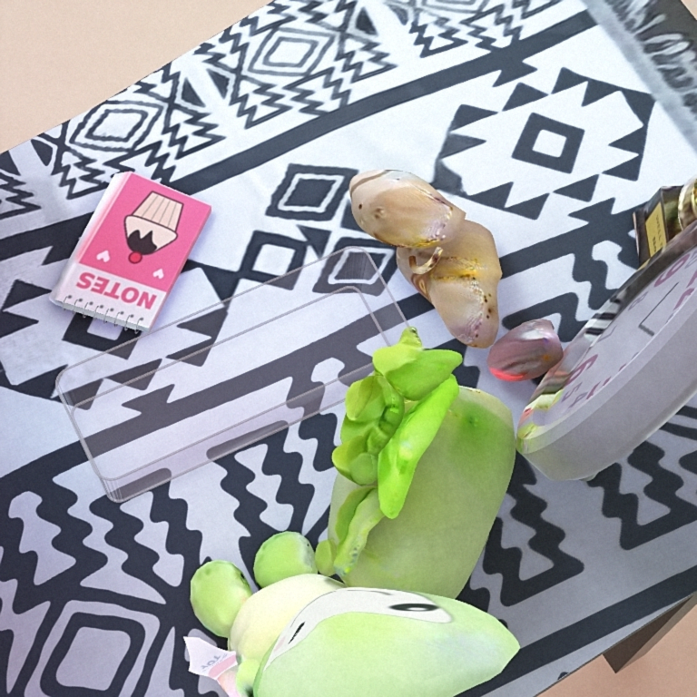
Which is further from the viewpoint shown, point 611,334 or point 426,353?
point 611,334

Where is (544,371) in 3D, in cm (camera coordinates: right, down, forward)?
(15.1, 1.8, 121.4)

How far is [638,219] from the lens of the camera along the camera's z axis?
1297mm

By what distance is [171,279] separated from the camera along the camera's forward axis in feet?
4.125

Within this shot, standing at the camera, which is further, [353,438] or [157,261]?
[157,261]

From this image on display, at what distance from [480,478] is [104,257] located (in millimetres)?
369

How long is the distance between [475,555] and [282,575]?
0.474 ft

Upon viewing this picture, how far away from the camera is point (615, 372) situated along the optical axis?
108.2 centimetres

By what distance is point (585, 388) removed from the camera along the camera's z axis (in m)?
1.121

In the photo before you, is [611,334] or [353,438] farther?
[611,334]

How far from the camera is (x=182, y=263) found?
126.8 cm

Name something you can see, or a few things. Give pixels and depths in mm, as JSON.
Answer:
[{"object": "pink notebook", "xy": [125, 262], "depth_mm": 1261}, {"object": "glossy tan lumpy figurine", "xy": [431, 248], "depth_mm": 1235}, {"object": "green cabbage plush", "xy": [416, 416], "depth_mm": 1031}]

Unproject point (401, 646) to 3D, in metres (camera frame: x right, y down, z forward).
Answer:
(0.033, 0.184, 0.975)

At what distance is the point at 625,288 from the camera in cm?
122.5

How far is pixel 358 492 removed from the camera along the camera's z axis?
106.8cm

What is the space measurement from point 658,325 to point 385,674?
31.1 centimetres

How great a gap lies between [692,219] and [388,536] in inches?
13.94

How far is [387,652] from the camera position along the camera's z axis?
0.968 m
